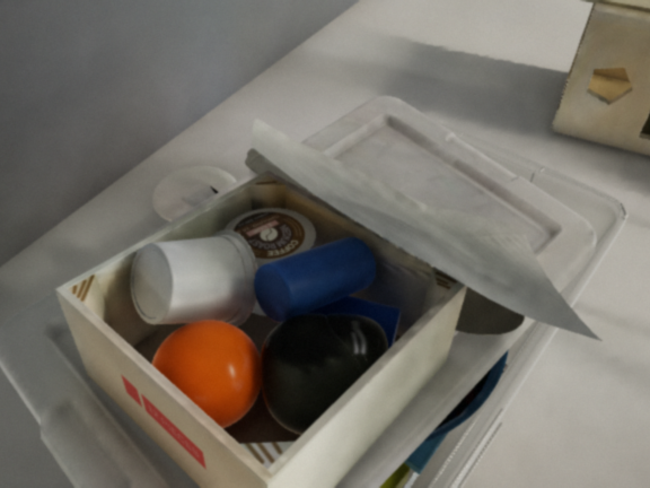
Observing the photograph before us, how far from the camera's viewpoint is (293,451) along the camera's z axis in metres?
0.20

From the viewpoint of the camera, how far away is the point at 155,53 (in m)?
0.56

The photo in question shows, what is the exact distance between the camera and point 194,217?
0.963ft

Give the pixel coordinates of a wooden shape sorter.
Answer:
[614, 63]

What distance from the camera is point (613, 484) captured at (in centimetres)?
37.9

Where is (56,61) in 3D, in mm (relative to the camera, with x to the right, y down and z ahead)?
(-219, -149, 468)

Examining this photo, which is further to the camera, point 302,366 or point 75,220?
point 75,220

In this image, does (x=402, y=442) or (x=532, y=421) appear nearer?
(x=402, y=442)

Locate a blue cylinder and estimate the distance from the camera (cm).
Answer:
(277,282), 26.0 cm

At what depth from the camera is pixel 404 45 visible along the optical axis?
0.78 metres

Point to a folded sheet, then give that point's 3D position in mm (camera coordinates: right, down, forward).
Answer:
(464, 238), at (76, -3, 310)

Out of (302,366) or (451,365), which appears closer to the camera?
(302,366)

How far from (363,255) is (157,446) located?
0.442 ft

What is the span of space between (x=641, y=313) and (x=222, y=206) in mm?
367

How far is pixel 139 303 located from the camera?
0.27m

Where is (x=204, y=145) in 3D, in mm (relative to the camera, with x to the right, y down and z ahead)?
(-131, -107, 622)

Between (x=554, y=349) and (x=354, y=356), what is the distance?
270 millimetres

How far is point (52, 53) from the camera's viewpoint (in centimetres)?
46.2

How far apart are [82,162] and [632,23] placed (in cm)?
53.1

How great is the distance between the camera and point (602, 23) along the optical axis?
54.8 cm
